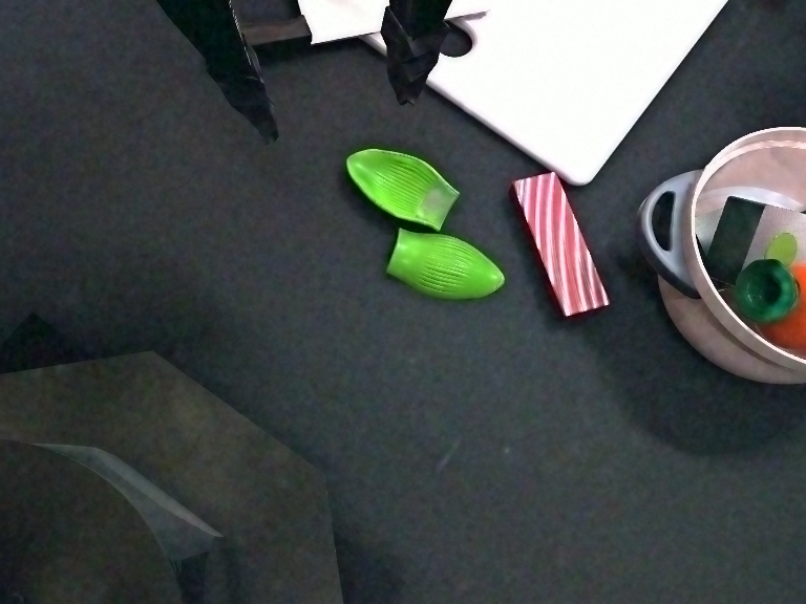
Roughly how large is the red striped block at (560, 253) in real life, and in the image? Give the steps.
True span ≈ 7.7 cm
Edge pixels: (531, 177), (584, 315)
Span in the image = sqrt((584 - 531)^2 + (315 - 177)^2) = 148 px
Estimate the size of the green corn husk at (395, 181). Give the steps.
True span ≈ 5.8 cm
Edge pixels: (350, 156), (449, 211)
Span in the image = sqrt((449 - 350)^2 + (211 - 156)^2) = 113 px
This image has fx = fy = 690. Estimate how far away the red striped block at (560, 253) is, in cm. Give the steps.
Distance = focal length * true span / span in the image = 690 * 7.7 / 148 = 35.9 cm
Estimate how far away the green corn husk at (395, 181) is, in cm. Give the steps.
Distance = focal length * true span / span in the image = 690 * 5.8 / 113 = 35.4 cm
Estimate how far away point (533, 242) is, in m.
0.346
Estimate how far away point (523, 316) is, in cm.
34.2
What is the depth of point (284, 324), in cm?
33.1
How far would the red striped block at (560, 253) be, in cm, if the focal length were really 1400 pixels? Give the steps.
Distance = focal length * true span / span in the image = 1400 * 7.7 / 148 = 72.8 cm
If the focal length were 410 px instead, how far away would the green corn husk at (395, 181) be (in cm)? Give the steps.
Distance = focal length * true span / span in the image = 410 * 5.8 / 113 = 21.0 cm
